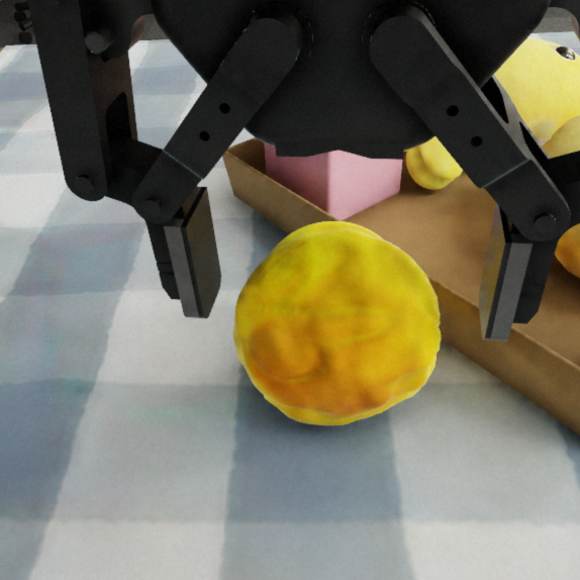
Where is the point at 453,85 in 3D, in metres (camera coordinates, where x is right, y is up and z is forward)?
(0.034, 0.042, 0.124)

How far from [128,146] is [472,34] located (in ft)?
0.31

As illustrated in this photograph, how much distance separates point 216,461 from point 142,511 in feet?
0.09

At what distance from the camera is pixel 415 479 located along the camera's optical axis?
0.608 ft

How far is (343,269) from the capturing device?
0.17m

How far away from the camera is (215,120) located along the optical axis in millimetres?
138

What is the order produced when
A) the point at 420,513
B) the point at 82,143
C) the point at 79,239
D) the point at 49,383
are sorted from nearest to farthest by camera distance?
1. the point at 82,143
2. the point at 420,513
3. the point at 49,383
4. the point at 79,239

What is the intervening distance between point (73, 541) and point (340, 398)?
0.290 feet

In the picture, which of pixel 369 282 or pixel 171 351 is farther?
pixel 171 351

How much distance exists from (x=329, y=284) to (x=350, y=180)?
0.12 m

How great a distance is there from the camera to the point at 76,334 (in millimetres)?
240

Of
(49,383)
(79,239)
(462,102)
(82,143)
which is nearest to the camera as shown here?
(462,102)

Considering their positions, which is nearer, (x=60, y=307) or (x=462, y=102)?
(x=462, y=102)

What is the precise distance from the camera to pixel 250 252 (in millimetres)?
277

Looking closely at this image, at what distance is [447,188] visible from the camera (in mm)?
305

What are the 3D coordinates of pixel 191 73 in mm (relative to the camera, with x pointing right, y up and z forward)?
(-74, 162, 449)

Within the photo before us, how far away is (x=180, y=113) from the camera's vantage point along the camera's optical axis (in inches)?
15.58

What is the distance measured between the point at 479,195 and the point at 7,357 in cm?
22.7

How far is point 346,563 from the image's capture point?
16.6cm

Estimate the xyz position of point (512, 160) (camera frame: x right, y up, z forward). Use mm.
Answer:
(49, 29, 133)

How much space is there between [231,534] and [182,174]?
0.10m

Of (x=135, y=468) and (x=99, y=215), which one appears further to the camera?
(x=99, y=215)

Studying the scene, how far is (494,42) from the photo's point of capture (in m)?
0.12
